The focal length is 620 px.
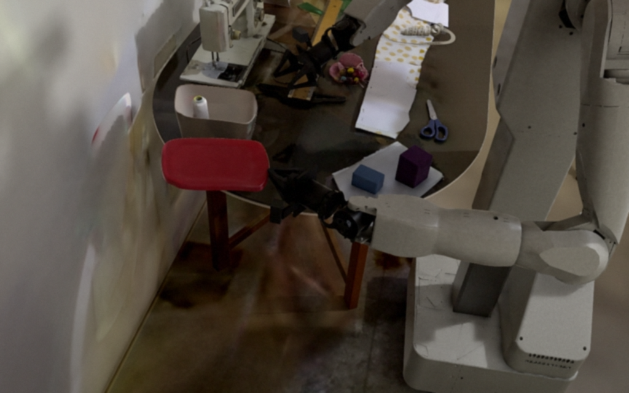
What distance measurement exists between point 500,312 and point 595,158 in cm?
97.8

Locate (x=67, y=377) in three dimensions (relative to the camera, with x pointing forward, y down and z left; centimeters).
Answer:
(170.3, 50.1, 68.3)

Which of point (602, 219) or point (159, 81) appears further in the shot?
point (159, 81)

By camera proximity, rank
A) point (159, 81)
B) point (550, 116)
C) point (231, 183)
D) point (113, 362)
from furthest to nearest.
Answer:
1. point (113, 362)
2. point (159, 81)
3. point (550, 116)
4. point (231, 183)

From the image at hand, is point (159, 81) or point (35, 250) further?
point (159, 81)

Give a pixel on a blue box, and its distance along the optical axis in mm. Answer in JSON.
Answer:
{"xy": [362, 175], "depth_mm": 1515}

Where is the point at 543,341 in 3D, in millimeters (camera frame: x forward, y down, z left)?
(1778, 419, -662)

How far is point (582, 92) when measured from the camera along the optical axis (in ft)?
3.702

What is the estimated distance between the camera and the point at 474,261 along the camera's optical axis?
1.185 meters

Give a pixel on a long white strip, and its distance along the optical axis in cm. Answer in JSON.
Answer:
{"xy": [387, 89], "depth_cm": 187.3}

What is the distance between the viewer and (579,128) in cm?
114.3

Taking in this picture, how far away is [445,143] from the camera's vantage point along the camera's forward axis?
1.717 m

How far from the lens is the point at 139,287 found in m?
2.093

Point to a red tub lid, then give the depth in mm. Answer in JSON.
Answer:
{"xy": [207, 172], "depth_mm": 1287}

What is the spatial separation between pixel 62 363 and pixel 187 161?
29.53 inches

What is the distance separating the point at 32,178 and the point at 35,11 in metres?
0.356

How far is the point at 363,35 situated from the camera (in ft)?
5.398

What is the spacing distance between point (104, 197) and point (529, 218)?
114.8 centimetres

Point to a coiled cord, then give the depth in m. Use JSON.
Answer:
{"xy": [415, 29], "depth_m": 2.099}

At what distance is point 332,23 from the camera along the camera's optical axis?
2151 millimetres

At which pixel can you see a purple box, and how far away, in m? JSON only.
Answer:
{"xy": [414, 158], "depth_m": 1.508}

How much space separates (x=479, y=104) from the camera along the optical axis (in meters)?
1.861
